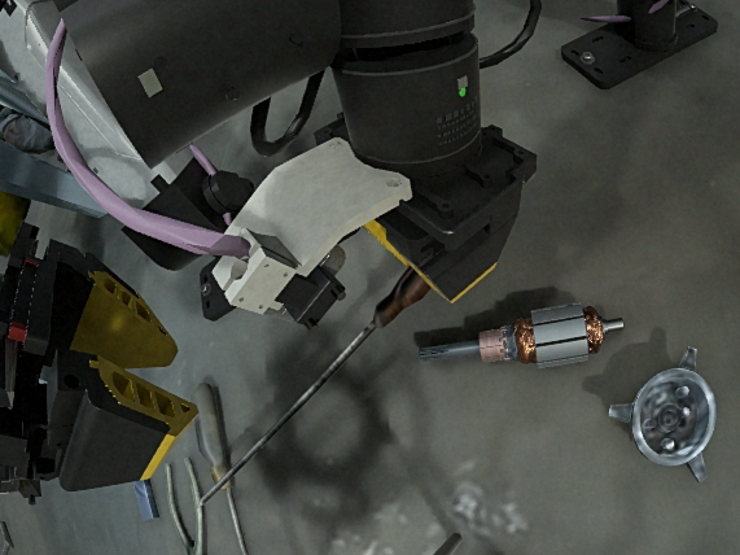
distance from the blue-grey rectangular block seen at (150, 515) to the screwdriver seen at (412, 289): 0.39m
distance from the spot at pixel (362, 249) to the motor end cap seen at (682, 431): 0.29m
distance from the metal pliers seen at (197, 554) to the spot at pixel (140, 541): 0.13m
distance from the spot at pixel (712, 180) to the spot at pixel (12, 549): 1.46m
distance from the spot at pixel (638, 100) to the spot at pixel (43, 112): 0.48m
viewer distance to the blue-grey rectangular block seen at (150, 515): 0.33m
